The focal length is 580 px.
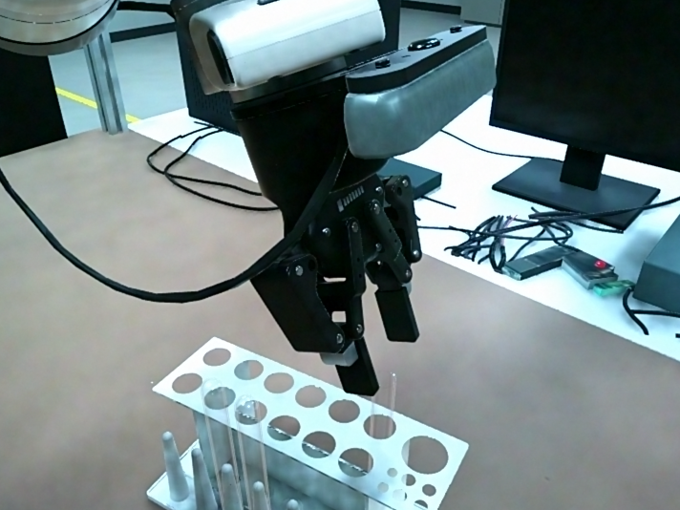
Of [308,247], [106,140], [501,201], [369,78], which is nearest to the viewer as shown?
[369,78]

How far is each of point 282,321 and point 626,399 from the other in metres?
0.41

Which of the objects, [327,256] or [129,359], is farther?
[129,359]

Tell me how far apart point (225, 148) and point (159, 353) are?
0.60m

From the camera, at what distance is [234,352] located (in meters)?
0.47

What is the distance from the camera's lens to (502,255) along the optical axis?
0.77 m

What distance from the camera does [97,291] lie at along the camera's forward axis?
2.347ft

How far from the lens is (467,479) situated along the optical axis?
18.91 inches

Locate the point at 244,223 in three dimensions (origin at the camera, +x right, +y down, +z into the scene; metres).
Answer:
(-0.142, -0.046, 0.863)

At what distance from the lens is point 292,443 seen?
39.3 cm

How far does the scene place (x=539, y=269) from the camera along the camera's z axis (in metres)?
0.74

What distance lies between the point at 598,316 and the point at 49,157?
0.98m

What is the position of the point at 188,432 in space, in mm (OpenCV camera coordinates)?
(-138, 162, 526)

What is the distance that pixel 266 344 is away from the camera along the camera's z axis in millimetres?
629

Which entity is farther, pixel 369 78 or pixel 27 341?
pixel 27 341

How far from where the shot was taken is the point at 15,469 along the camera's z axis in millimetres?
492

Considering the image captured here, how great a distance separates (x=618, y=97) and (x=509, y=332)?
421mm
